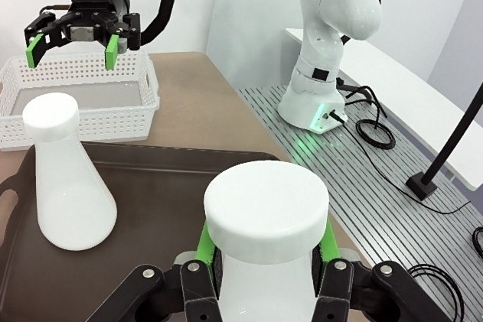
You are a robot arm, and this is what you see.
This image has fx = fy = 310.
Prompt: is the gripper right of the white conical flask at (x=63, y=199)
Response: yes

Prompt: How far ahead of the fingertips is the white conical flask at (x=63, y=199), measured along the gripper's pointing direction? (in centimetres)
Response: 7.9

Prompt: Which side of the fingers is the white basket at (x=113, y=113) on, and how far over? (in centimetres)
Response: left: 21.4

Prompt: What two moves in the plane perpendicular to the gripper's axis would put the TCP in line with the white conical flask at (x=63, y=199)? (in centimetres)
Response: left: 19.9, down: 4.7

